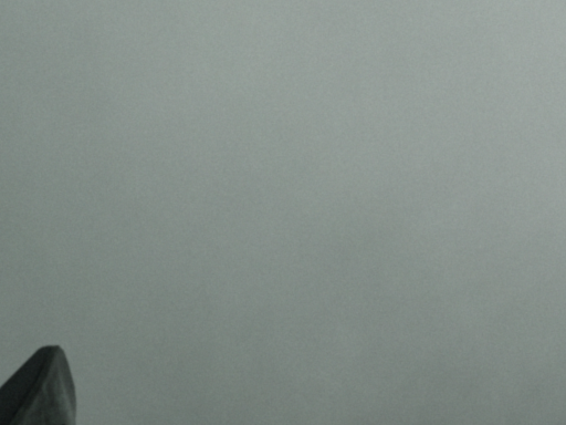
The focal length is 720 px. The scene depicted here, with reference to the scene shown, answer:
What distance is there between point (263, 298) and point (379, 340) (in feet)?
0.221

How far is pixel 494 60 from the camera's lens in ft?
1.198

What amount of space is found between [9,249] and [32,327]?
0.044m

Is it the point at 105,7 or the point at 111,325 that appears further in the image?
the point at 111,325

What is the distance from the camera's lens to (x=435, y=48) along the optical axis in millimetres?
363

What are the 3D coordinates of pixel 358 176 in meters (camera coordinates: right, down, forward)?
(0.039, -0.019, 0.373)

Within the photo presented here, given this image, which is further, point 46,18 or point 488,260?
point 488,260

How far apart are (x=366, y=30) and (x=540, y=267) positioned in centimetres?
15.6

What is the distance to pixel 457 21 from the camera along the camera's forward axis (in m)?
0.361

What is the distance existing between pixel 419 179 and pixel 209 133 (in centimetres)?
11.2

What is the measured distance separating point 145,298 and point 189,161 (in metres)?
0.077

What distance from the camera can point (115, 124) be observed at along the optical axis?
36.5 cm

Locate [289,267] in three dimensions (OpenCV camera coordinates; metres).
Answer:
(0.003, 0.029, 0.380)

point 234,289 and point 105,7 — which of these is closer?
point 105,7

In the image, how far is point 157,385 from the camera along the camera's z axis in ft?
1.279

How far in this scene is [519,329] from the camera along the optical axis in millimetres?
390

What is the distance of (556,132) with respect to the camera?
37.2cm

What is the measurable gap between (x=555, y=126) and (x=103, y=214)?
0.239 m

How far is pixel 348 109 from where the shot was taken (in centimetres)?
36.7

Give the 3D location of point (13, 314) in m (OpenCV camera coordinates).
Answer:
(-0.144, 0.055, 0.381)

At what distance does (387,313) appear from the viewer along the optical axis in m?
0.386
